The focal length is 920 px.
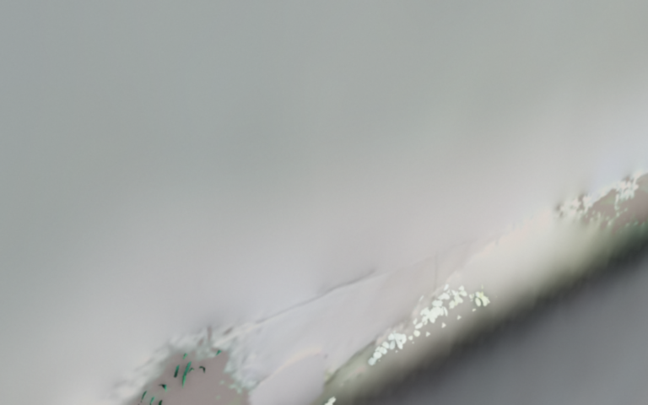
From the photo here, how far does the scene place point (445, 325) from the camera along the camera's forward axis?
1.184m

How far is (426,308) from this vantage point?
1144mm

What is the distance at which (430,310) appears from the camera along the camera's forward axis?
1153 millimetres

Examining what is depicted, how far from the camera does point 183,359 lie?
914mm

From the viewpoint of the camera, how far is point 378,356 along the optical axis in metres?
1.105

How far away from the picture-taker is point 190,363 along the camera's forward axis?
3.037 feet

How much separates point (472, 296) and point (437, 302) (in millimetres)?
67

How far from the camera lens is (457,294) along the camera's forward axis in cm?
117.5

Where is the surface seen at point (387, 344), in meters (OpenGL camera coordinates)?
(0.077, -0.172, -1.113)

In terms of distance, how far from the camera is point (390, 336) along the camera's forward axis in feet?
3.663

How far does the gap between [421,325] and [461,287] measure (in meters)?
0.076

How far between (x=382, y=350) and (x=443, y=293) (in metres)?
0.111

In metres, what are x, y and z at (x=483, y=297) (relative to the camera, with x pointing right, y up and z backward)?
(0.208, -0.124, -1.206)

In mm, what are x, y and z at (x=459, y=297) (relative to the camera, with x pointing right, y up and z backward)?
(173, -121, -1176)

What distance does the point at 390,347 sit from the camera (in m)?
1.120

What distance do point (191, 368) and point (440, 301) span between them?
359mm
